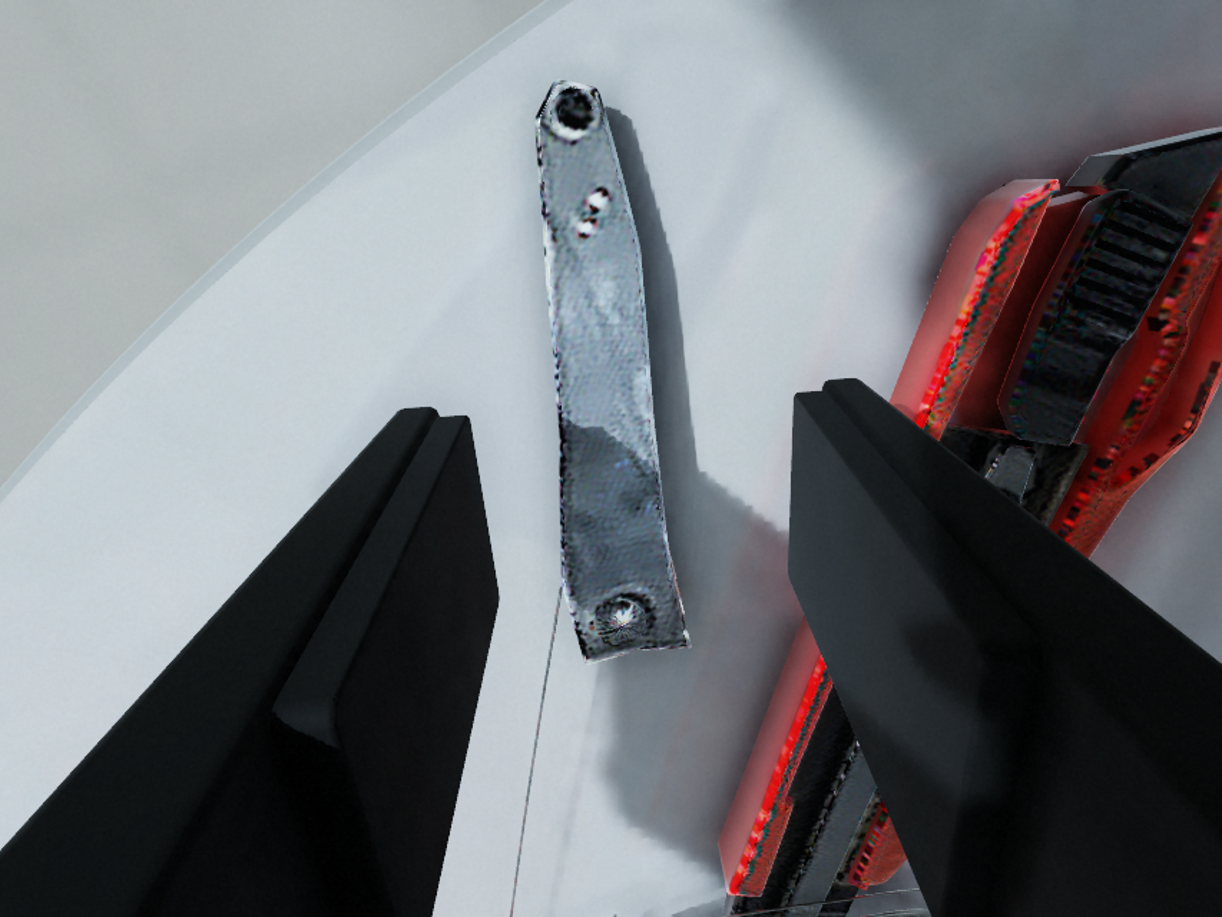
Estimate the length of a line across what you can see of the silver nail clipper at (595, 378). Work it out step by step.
Actual size ≈ 7.5 cm
Opposite edges: (557, 78), (631, 653)
Apparent size = sqrt((631 - 557)^2 + (653 - 78)^2) = 580 px
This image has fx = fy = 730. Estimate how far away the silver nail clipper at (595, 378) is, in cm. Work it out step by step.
Depth = focal length * actual size / apparent size = 730 * 7.5 / 580 = 9.4 cm
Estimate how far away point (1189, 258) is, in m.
0.094
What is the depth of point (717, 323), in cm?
10.4
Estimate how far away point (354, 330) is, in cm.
10.0
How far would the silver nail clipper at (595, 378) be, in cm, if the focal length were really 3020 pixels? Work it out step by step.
Depth = focal length * actual size / apparent size = 3020 * 7.5 / 580 = 39.1 cm
